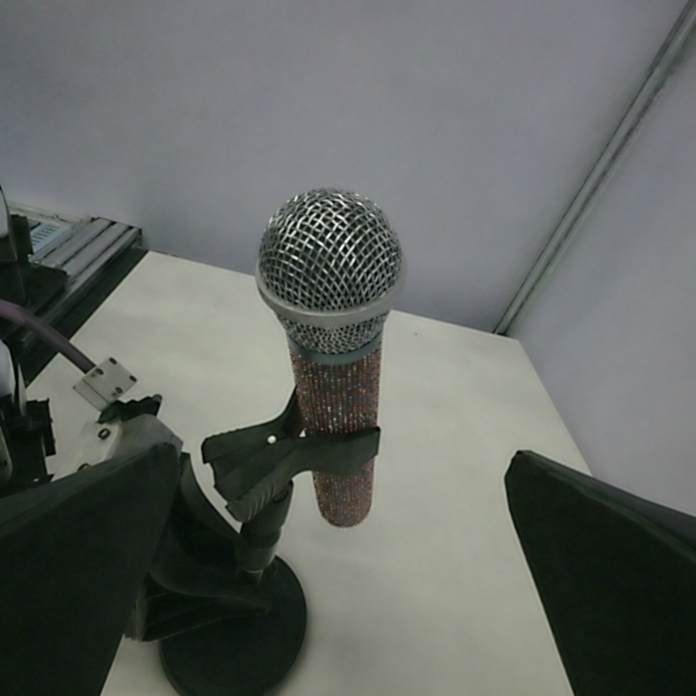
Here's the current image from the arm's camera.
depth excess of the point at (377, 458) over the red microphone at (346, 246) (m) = 0.378
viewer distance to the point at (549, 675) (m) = 0.362
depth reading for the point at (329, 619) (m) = 0.350
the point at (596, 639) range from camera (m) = 0.073
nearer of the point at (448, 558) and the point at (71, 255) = point at (448, 558)
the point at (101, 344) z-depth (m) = 0.520
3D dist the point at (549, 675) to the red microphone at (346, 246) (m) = 0.431
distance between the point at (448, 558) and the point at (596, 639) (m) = 0.389
